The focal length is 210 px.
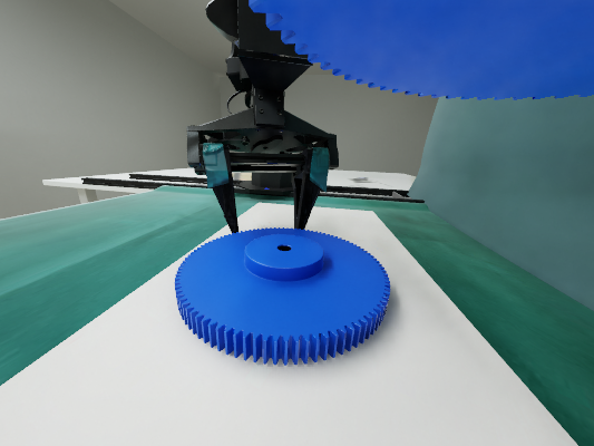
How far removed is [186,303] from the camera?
0.358 feet

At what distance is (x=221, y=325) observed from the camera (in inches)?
3.82

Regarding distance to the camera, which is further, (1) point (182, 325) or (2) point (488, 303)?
(2) point (488, 303)

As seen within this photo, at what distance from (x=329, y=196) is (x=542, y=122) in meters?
0.364

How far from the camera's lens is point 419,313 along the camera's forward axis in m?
0.136

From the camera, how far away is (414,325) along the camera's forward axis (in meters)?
0.126

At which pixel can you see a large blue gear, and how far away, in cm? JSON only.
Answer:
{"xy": [260, 307], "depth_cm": 11.0}

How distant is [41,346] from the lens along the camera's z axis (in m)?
0.112

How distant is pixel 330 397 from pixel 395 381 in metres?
0.030

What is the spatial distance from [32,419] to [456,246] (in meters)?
0.376

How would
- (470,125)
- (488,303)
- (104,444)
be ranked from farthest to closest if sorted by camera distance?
(470,125)
(488,303)
(104,444)

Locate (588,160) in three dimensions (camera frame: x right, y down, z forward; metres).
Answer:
(0.272, -0.059, 0.211)

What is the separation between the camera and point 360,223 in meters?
0.312

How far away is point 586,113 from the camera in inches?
8.56

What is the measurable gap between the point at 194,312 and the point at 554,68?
141 millimetres

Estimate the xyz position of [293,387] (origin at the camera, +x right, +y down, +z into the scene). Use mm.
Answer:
(-2, 68, 87)

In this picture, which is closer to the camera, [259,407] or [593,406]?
[259,407]

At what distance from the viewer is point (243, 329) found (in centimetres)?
9.6
